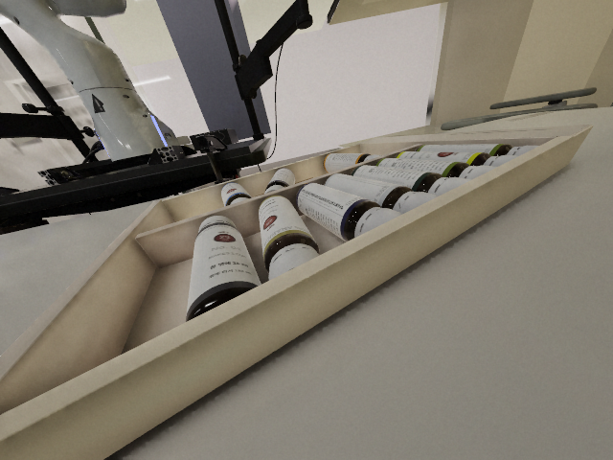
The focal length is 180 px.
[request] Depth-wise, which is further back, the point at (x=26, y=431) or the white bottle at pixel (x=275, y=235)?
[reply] white bottle at pixel (x=275, y=235)
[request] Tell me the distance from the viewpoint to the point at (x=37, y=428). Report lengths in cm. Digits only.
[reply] 3.1
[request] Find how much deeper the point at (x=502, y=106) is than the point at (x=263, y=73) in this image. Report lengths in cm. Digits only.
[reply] 43.7
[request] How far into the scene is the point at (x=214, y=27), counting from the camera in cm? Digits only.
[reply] 126.5
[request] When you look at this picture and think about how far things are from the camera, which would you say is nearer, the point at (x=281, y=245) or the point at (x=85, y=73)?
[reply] point at (x=281, y=245)
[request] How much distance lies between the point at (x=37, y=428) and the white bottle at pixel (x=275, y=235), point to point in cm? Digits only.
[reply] 6.3
